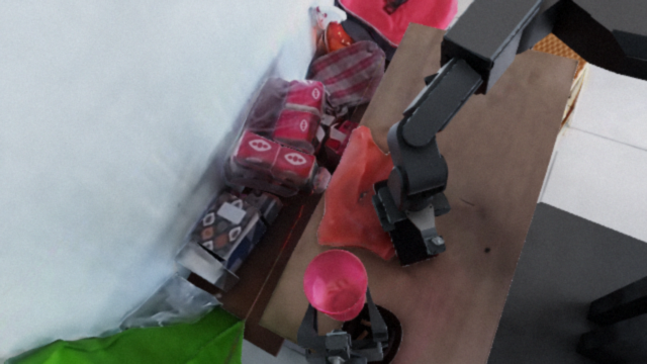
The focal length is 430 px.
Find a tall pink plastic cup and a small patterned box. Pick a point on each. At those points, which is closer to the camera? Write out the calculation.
Tall pink plastic cup: at (330, 294), depth ≈ 70.8 cm
Small patterned box: at (217, 239), depth ≈ 110.3 cm
Comparison: 70.8 < 110.3
Closer to the camera: tall pink plastic cup
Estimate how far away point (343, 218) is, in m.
0.85
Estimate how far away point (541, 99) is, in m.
0.92
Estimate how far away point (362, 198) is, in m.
0.86
